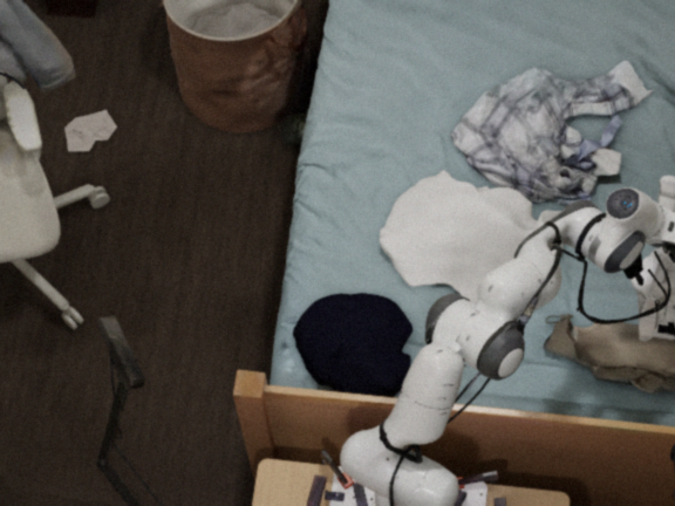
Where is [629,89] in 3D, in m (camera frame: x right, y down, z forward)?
(0.718, -0.402, 4.687)

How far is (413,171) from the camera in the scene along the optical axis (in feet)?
15.268

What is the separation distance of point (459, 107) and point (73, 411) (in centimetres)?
141.7

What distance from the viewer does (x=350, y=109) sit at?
4720mm

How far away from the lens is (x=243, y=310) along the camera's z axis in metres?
5.372

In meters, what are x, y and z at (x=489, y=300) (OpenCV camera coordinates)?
(0.299, 0.093, 3.755)

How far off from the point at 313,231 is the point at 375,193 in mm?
178

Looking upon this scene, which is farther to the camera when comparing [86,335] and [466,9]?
[86,335]

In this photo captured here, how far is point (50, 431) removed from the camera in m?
5.244

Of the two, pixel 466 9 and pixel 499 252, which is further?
pixel 466 9

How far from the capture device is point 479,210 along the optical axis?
4.487m

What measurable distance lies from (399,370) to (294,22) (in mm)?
1364

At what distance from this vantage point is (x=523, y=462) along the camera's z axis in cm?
442.2

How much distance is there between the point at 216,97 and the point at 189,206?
32.5 centimetres

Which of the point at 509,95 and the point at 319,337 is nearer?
the point at 319,337

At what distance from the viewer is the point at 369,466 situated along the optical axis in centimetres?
382.7

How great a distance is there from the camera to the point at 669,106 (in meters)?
4.669
